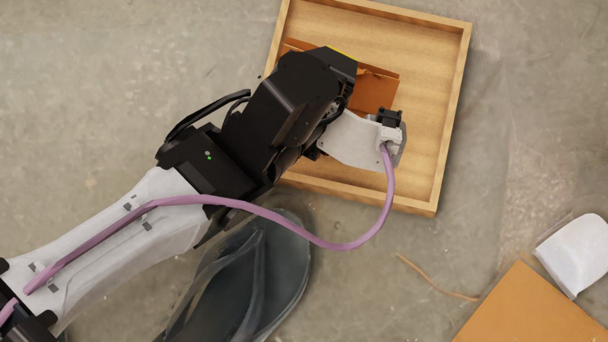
Find the real distance, not the image one, between the foam offcut near 578,248 and the wooden tray near 346,194.
(A) 5 cm
(B) 24 cm
(C) 11 cm
=> B
Give the depth of the foam offcut near 578,248 relative to the camera.
(A) 70 cm
(B) 318 cm
(C) 192 cm
(D) 116 cm
=> D
Depth estimate for the wooden tray near 346,194, please.
(A) 117 cm
(B) 205 cm
=> A
So how far away from us is the point at 492,265 in this picture?
(A) 558 cm
(B) 256 cm
(C) 118 cm
(D) 54 cm
=> C
Tell me the distance between the camera and the point at 470,190.
(A) 220 cm
(B) 120 cm
(C) 403 cm
=> B
Estimate how far the point at 492,265 lies from the point at 176,73 in the physical scene.
(A) 20 cm
(B) 38 cm
(C) 73 cm
=> B
How far is the point at 223,299 from where the picture was taken?
(A) 59 cm
(B) 113 cm
(C) 218 cm
(D) 30 cm
=> B
Identify whichever of the point at 176,73 and the point at 159,192 lies farther from the camera.
(A) the point at 176,73
(B) the point at 159,192
=> A
